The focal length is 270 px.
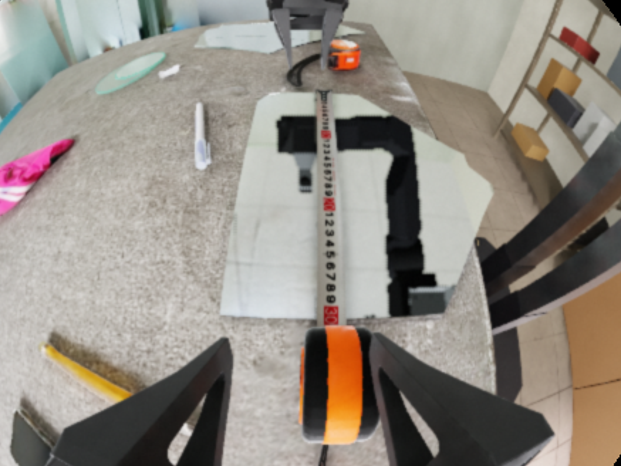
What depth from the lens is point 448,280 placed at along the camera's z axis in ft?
0.66

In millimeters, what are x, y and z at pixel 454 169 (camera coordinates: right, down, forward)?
(167, -74, 272)

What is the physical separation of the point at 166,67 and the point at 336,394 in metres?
0.61

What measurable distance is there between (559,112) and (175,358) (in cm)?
195.2

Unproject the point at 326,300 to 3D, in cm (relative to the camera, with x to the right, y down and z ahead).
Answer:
(1.1, 4.9, 18.7)

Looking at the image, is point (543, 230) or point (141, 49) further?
point (141, 49)

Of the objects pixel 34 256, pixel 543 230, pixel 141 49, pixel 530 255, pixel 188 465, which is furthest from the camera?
pixel 141 49

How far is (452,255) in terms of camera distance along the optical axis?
21.4 centimetres

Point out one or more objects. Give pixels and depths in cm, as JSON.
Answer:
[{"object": "mirror", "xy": [397, 252], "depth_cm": 21.4}, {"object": "orange tape measure", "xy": [338, 50], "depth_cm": 35.8}, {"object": "pink cloth", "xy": [4, 192], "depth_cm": 22.9}, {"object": "glass cutter", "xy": [83, 374], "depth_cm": 13.4}]

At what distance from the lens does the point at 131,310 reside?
18.0 cm

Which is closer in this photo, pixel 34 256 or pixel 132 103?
pixel 34 256

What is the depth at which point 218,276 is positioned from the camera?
0.20m

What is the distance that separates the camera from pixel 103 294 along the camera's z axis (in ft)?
0.60

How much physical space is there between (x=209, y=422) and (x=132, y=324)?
0.15 metres

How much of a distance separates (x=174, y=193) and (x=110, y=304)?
12.6 centimetres

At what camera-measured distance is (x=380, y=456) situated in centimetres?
13.4

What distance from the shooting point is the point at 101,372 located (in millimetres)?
149

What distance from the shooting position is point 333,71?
0.39m
